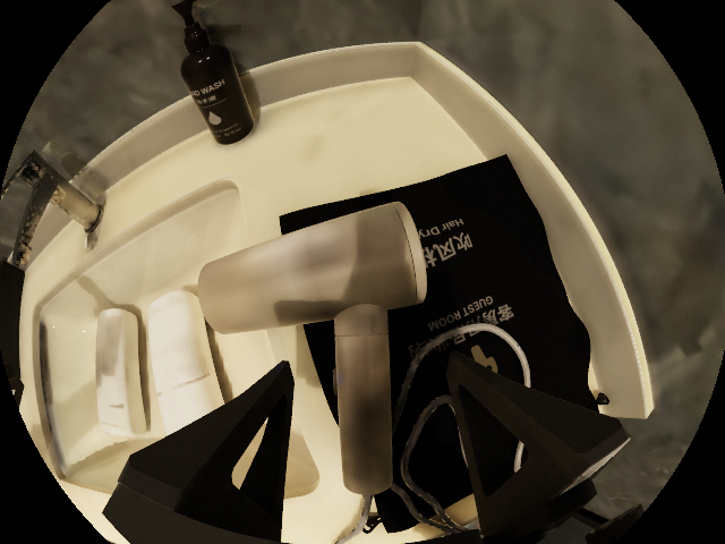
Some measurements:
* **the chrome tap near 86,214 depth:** 20.9 centimetres.
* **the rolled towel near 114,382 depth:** 23.8 centimetres.
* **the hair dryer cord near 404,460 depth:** 14.7 centimetres.
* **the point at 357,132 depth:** 27.1 centimetres.
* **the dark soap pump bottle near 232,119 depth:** 23.4 centimetres.
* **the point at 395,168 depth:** 25.1 centimetres.
